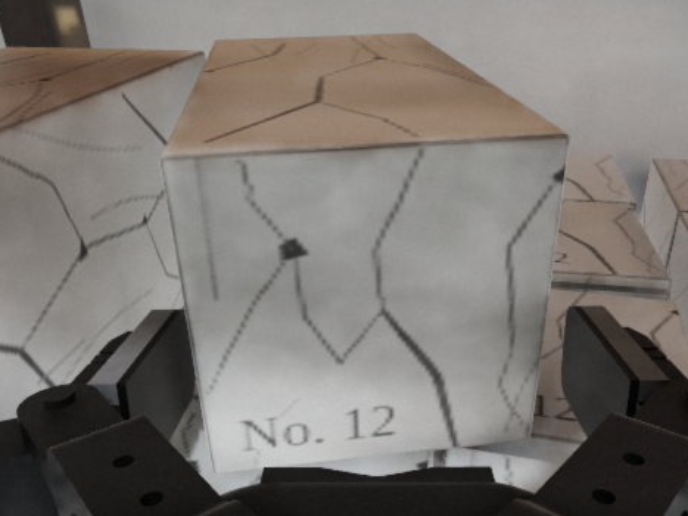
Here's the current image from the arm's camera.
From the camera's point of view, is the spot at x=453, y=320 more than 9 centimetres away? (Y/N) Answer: Y
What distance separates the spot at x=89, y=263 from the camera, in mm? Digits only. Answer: 166
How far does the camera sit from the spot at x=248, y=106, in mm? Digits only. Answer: 146
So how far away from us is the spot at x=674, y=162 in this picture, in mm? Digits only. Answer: 333
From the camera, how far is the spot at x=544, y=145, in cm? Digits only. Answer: 12.1
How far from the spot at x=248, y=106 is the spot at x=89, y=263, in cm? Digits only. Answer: 5.9
